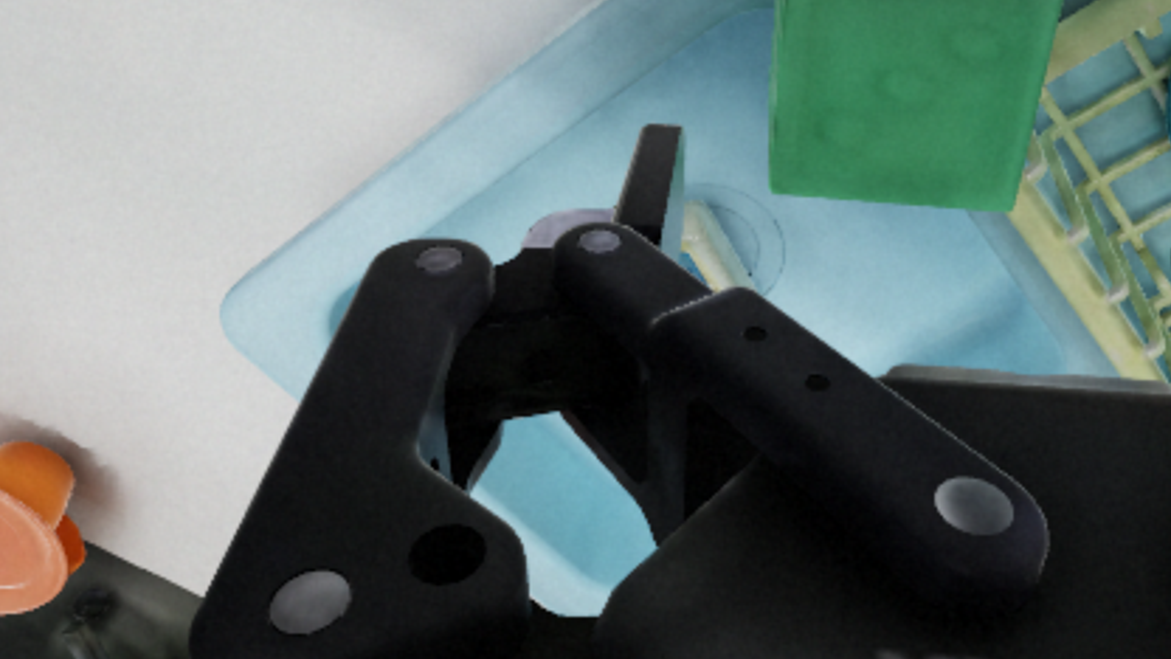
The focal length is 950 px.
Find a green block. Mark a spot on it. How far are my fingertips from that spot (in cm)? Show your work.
Where the fingertips would meet: at (922, 157), depth ≈ 17.1 cm
Green block: at (896, 18), depth ≈ 18.9 cm
Ahead = object depth − fingertip depth = 18.9 − 17.1 = 1.8 cm
Right of the fingertips ≈ -0.1 cm
Down from the fingertips ≈ -2.8 cm
Total distance = √(ahead² + right² + down²) = √(1.8² + (-0.1)² + (-2.8)²) = 3.3 cm
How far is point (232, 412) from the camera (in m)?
0.460
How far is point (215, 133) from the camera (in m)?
0.385
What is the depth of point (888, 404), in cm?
8.5
